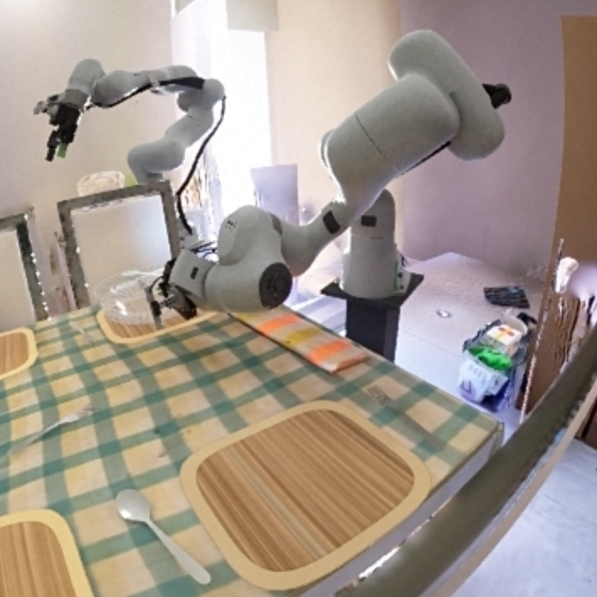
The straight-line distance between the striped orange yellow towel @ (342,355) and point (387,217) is 34.3 cm.
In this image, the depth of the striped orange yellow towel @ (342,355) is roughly 71.4 cm.
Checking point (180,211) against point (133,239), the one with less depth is point (133,239).
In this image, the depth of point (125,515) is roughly 39.1 cm.
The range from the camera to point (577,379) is 17.0 cm.
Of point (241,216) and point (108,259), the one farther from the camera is point (108,259).
